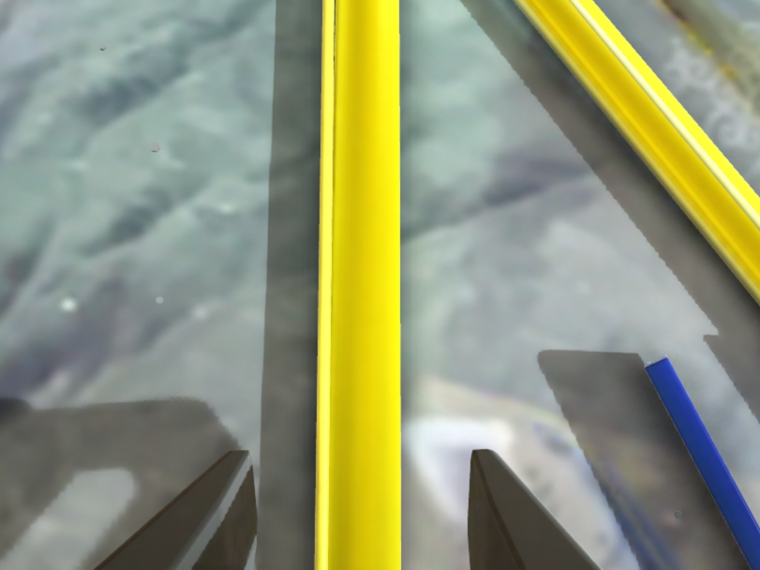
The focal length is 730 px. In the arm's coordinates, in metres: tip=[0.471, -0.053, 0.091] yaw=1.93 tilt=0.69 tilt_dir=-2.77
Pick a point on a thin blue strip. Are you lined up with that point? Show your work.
Thin blue strip: pixel (733, 514)
Spot straight below the gripper: (368, 477)
Error right in the image ≈ 0.058 m
Error up in the image ≈ -0.006 m
Image right, in the arm's axes = (cos(yaw), sin(yaw)) = (cos(1.93), sin(1.93)) = (-0.352, 0.936)
Image up, in the arm's axes = (-sin(yaw), cos(yaw)) = (-0.936, -0.352)
Move = error right × image right + error up × image up = 0.058 × (-0.352, 0.936) + (-0.006) × (-0.936, -0.352) = (-0.015, 0.056) m
Target = tip + move = (0.471, -0.053) + (-0.015, 0.056) = (0.456, 0.003) m
Distance to move = √((-0.015)² + 0.056²) = 0.058 m
Lined up (within 0.02 m)? 0.058 ≥ 0.02, so no
